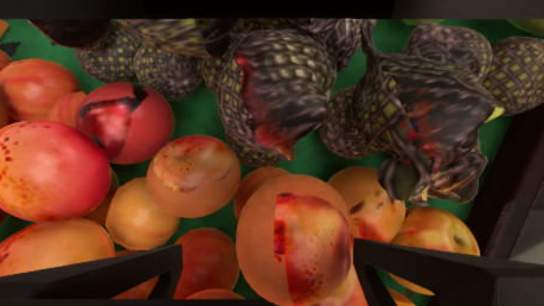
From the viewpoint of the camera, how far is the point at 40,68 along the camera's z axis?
0.25 m

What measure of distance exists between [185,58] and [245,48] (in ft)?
0.39

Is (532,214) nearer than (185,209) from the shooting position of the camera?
No

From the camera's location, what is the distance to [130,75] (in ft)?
0.92

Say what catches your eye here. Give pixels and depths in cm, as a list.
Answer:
- red-orange fruit (52, 184): 15.8 cm
- orange fruit (194, 184): 19.1 cm
- orange apple (281, 246): 12.5 cm
- dark scaly fruit (404, 99): 13.7 cm

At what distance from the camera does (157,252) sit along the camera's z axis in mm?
98

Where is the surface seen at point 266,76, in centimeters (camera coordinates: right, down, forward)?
(-0.4, -4.6, 14.4)

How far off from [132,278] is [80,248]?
126 mm

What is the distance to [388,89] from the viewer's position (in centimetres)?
14.6

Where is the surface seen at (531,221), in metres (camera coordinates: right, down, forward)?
(0.677, 0.178, 0.645)

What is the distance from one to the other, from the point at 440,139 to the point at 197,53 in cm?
14.4

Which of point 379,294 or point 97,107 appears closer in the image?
point 379,294

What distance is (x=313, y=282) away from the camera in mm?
124

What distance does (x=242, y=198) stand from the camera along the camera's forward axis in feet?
0.71

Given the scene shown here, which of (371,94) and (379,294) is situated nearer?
(379,294)

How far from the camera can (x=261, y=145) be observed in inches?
6.32

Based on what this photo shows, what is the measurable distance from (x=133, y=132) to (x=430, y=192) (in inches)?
8.39

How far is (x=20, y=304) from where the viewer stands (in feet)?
0.15
